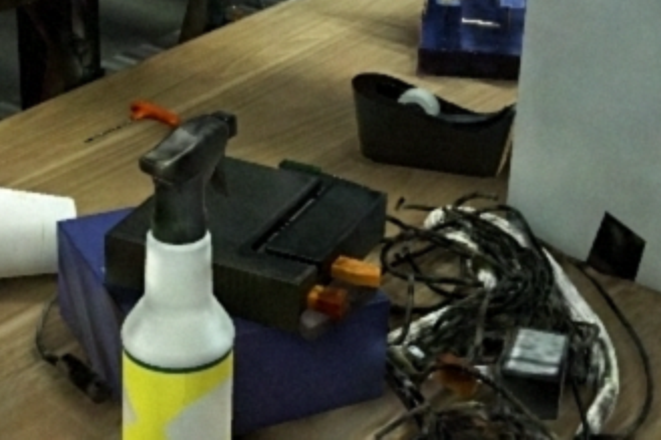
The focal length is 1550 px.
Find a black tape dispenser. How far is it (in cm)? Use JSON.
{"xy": [396, 145], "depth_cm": 143.0}
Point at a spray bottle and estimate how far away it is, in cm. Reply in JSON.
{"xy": [195, 382], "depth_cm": 93.0}
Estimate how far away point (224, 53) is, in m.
1.684
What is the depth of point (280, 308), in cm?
101.7
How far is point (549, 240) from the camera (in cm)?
130.4
